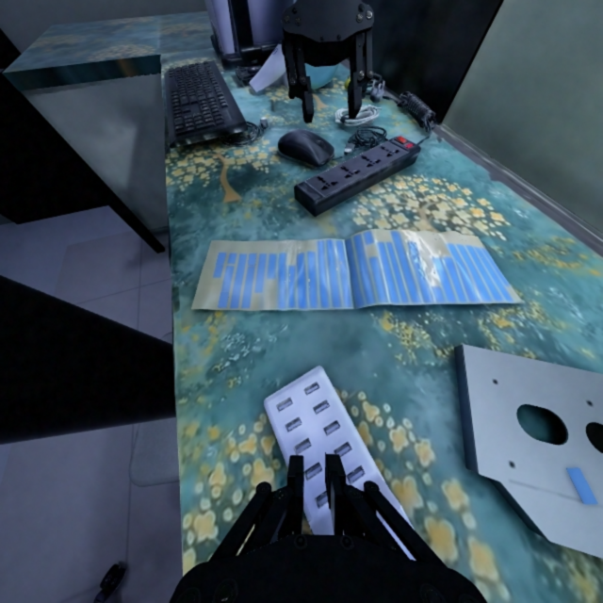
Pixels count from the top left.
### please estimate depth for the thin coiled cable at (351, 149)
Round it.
14 inches

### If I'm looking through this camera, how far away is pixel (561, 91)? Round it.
10 inches

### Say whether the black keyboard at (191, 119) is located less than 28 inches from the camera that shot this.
yes

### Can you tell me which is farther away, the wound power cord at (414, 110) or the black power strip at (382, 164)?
the wound power cord

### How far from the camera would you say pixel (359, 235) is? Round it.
10 inches

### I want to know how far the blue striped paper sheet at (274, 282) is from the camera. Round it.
9 inches

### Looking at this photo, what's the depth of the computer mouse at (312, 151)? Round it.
13 inches

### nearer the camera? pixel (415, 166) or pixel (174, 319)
pixel (174, 319)

